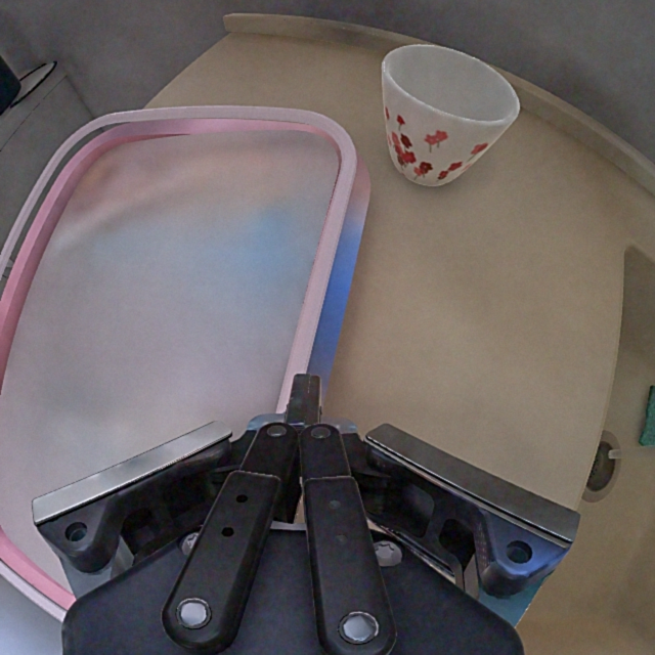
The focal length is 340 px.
The z-distance from the camera to the pink rectangular container at (323, 337) is 161 millimeters.
The white mug at (451, 91) has a depth from the camera of 198 millimeters.
In the real scene, the spot at pixel (81, 100) and the pink rectangular container at (323, 337) are separated by 840 millimeters, point to point.
Comparing the spot at pixel (338, 553) with the spot at pixel (380, 22), the object at greater depth is the spot at pixel (380, 22).
The distance between the camera and the spot at pixel (259, 244) comes out to 161 millimeters.
Depth-wise, of the spot at pixel (547, 28) and the spot at pixel (221, 271), the nearer is the spot at pixel (221, 271).
